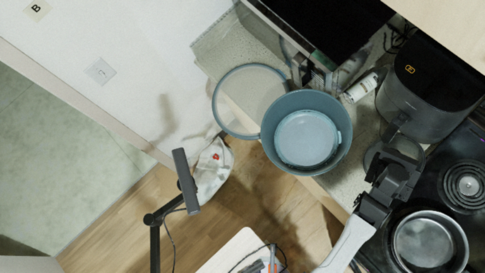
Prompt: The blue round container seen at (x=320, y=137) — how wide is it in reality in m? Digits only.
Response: 0.22

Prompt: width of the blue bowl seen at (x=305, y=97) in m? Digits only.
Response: 0.30

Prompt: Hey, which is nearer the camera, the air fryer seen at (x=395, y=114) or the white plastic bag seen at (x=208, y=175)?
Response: air fryer

